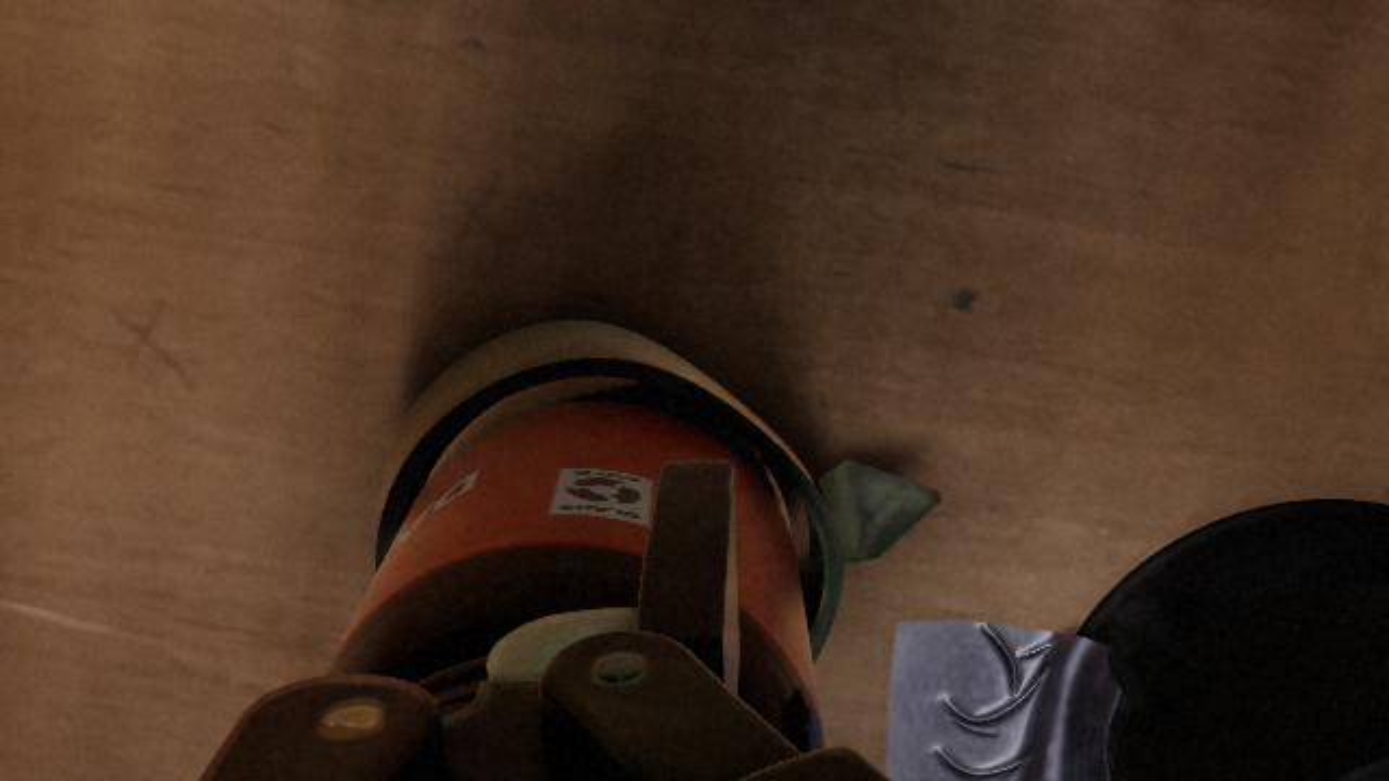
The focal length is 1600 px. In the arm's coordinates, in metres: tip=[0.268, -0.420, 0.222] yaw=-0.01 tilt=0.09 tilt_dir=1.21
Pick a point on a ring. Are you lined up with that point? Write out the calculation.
Ring: pixel (873, 523)
Going straight down, the gripper lands at: (904, 273)
Offset right in the image ≈ -0.008 m
Offset up in the image ≈ -0.042 m
Image right, in the arm's axes = (cos(yaw), sin(yaw)) = (cos(-0.01), sin(-0.01)) = (1.000, -0.010)
Image up, in the arm's axes = (-sin(yaw), cos(yaw)) = (0.010, 1.000)
Move = offset right × image right + offset up × image up = -0.008 × (1.000, -0.010) + (-0.042) × (0.010, 1.000) = (-0.008, -0.042) m
Target = tip + move = (0.268, -0.420) + (-0.008, -0.042) = (0.260, -0.462) m
Length of the move = √((-0.008)² + (-0.042)²) = 0.043 m
Lined up (within 0.02 m)? 0.043 ≥ 0.02, so no
